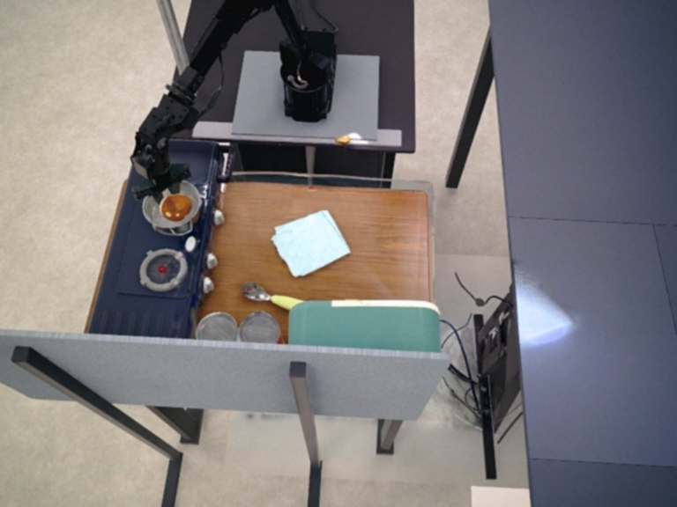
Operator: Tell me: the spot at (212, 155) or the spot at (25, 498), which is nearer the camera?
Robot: spot at (212, 155)
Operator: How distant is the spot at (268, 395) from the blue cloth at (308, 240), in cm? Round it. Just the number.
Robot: 30
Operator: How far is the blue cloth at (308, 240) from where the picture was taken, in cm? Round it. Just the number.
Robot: 111
